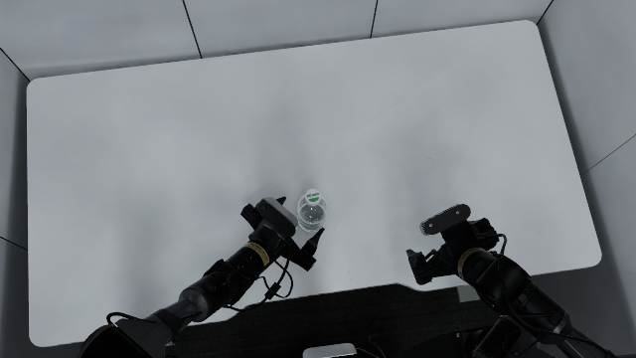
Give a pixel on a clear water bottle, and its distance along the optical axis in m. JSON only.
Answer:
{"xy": [317, 218], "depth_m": 1.254}

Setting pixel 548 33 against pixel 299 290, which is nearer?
pixel 299 290

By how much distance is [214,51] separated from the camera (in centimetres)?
148.9

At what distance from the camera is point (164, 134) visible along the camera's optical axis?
142.1cm

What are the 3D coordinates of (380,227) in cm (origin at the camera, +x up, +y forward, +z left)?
(-10.3, 136.8, -13.3)

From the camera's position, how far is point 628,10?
46.86 inches

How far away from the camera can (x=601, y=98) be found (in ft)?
4.356

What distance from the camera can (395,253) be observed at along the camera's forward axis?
135.2cm

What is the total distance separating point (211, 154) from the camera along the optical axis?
141.0 centimetres

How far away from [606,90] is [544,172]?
0.218m

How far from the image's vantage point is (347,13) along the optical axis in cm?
141.6

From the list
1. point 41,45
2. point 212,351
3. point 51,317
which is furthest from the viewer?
point 212,351

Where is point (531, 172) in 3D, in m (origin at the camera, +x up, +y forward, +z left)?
(0.014, 1.414, -0.473)

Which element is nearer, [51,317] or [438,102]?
[51,317]

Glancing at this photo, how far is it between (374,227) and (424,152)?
208mm

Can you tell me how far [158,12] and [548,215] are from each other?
0.932m

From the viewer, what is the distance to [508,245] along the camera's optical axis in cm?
136.2

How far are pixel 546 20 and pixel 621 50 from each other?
0.331 m
